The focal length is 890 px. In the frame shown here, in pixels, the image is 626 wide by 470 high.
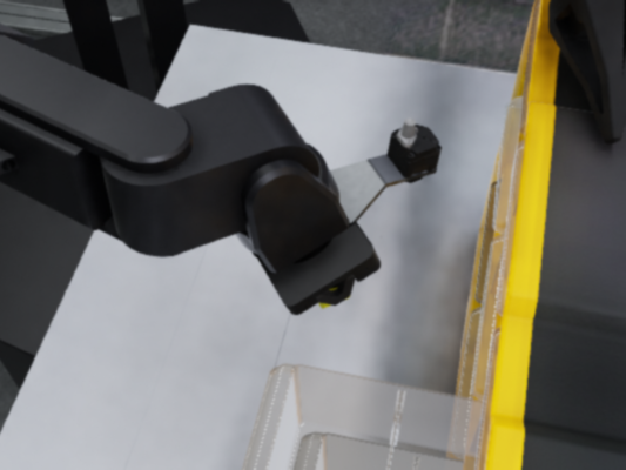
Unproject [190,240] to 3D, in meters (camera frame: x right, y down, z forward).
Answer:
(-0.068, 0.003, 0.498)

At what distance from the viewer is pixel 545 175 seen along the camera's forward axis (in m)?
0.455

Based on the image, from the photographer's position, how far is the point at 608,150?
0.465 m

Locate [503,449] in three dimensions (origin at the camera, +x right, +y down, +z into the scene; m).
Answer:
(0.079, 0.089, 0.373)

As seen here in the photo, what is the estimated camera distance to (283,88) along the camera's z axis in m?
0.924

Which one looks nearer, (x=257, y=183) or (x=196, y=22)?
(x=257, y=183)

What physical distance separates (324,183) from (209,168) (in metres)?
0.079

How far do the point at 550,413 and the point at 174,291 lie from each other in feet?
1.495

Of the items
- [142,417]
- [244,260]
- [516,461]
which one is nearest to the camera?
[516,461]

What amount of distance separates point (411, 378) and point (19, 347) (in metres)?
0.663

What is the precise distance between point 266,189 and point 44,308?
833 mm

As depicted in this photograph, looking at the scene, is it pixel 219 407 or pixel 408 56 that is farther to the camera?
pixel 408 56

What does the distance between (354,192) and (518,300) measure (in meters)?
0.184

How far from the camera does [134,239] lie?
0.494 m

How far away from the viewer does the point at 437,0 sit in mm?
1934

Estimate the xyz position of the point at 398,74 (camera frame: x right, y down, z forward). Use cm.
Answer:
(9.0, -16.8, 93.3)

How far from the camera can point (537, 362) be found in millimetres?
405

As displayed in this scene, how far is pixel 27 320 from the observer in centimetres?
122.0

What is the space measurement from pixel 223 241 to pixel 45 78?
0.341 m

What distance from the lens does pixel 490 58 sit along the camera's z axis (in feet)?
6.013

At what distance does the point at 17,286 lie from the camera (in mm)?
1252

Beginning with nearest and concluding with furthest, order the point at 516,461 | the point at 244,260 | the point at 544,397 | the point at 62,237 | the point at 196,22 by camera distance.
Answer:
the point at 516,461 < the point at 544,397 < the point at 244,260 < the point at 62,237 < the point at 196,22
